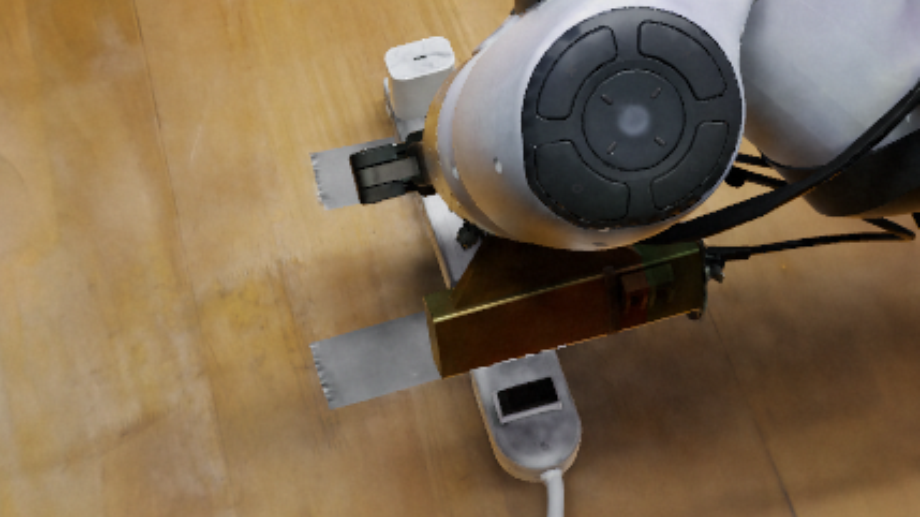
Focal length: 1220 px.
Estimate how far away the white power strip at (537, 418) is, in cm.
68.4
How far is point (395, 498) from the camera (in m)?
0.71
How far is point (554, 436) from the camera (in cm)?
68.4
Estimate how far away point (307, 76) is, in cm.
85.0
